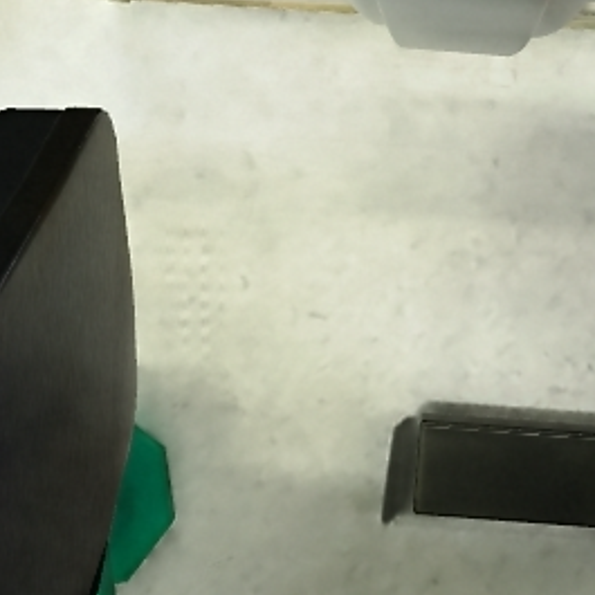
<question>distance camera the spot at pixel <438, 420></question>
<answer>38.6 inches</answer>
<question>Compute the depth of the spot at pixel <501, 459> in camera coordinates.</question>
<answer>38.5 inches</answer>
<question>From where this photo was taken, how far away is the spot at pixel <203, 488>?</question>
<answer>40.8 inches</answer>
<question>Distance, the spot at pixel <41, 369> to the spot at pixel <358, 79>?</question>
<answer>36.7 inches</answer>
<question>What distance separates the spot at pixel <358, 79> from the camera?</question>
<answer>38.6 inches</answer>
